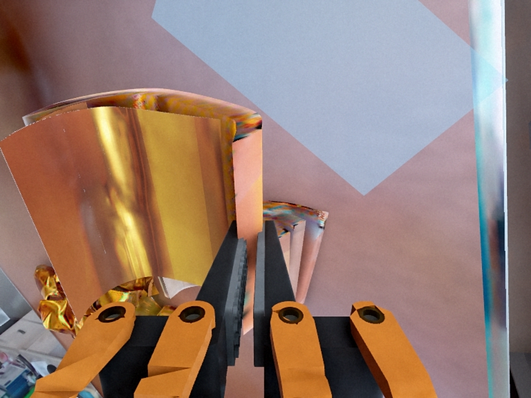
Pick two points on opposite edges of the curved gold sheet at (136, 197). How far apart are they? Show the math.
Actual span ≈ 8.8 cm
Edge pixels: (36, 229), (223, 171)
Span in pixels = √((223 - 36)² + (229 - 171)²) = 196 px
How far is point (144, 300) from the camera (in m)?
0.383
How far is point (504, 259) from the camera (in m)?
0.213
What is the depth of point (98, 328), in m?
0.067
